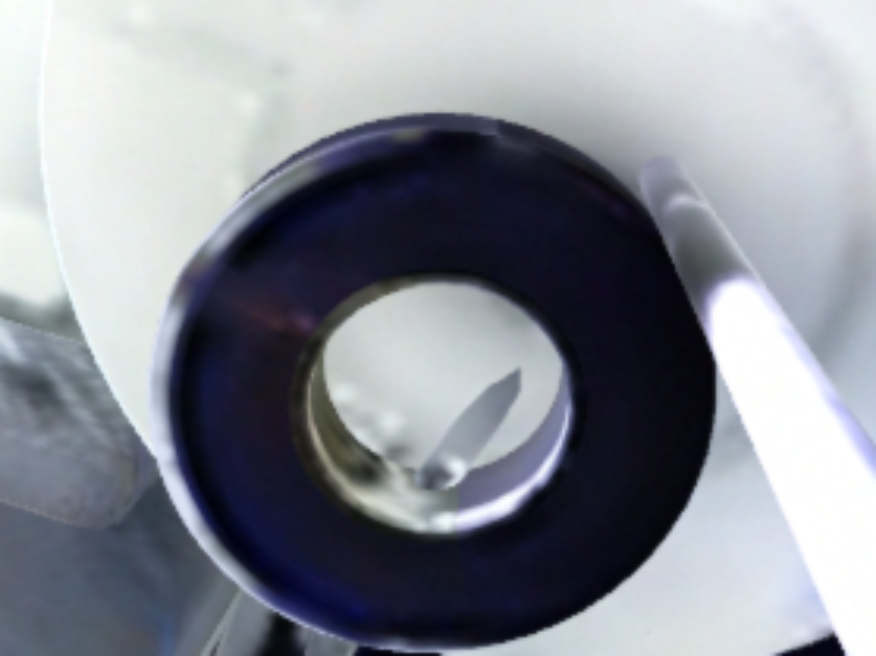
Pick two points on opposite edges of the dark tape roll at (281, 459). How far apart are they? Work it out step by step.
Real span ≈ 8.6 cm
Edges: (317, 141), (533, 633)
Span in the image = sqrt((533 - 317)^2 + (633 - 141)^2) = 537 px
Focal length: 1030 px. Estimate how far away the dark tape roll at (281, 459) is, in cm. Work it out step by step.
Depth = focal length * real span / span in the image = 1030 * 8.6 / 537 = 16.5 cm
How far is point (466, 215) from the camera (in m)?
0.151
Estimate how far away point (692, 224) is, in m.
0.126
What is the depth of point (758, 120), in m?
0.170
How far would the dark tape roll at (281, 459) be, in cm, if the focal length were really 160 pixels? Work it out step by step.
Depth = focal length * real span / span in the image = 160 * 8.6 / 537 = 2.6 cm
